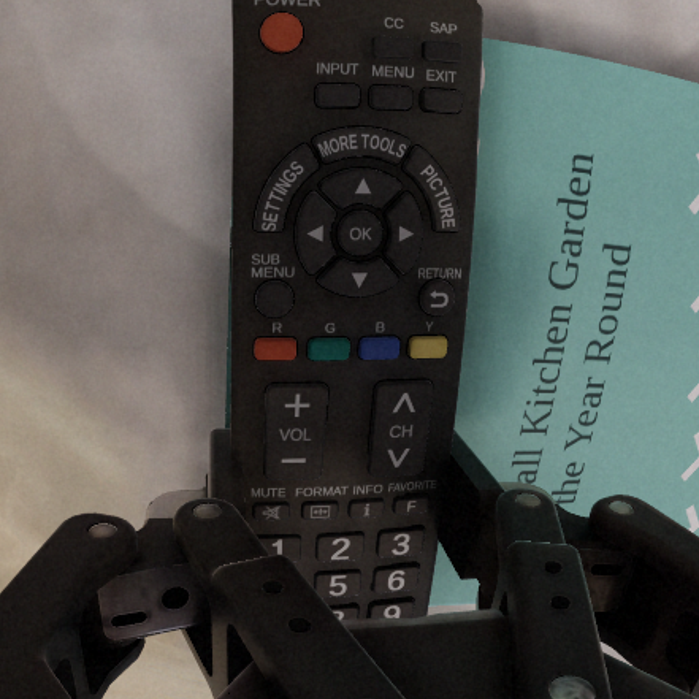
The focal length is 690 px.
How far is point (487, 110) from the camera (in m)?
0.145
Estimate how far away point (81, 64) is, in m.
0.170
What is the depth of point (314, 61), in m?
0.121
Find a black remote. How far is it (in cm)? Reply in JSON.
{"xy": [309, 202], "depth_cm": 12.8}
